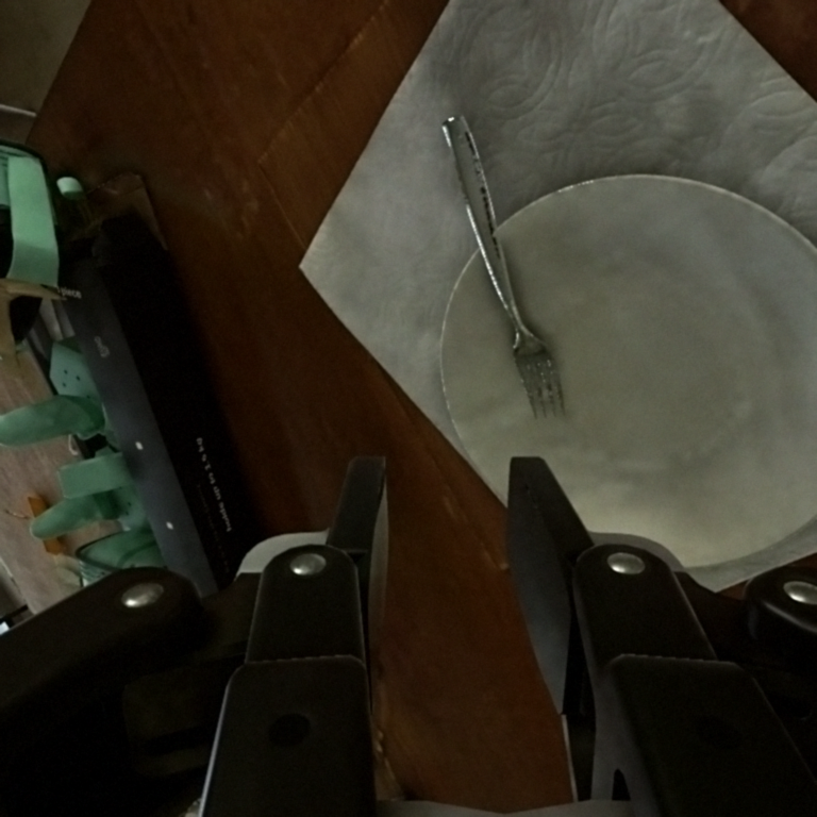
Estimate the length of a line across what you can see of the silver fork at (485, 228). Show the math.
Real span ≈ 18.0 cm
Opposite edges: (446, 120), (555, 415)
Span in pixels = √((555 - 446)² + (415 - 120)²) = 314 px
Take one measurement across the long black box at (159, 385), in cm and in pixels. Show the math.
Real span ≈ 10.1 cm
Opposite edges: (103, 404), (206, 371)
Span in pixels = √((206 - 103)² + (404 - 371)²) = 108 px
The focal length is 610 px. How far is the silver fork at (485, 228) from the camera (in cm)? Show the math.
Distance from the camera = focal length × real span / span in pixels = 610 × 18.0 / 314 = 35.0 cm
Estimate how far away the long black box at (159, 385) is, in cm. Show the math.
Distance from the camera = focal length × real span / span in pixels = 610 × 10.1 / 108 = 57.0 cm
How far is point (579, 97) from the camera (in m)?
0.309
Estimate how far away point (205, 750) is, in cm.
7.0
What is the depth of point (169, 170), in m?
0.500
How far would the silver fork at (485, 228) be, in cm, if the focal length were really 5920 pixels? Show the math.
Distance from the camera = focal length × real span / span in pixels = 5920 × 18.0 / 314 = 339.4 cm
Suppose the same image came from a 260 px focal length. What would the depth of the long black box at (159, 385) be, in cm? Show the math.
Distance from the camera = focal length × real span / span in pixels = 260 × 10.1 / 108 = 24.3 cm
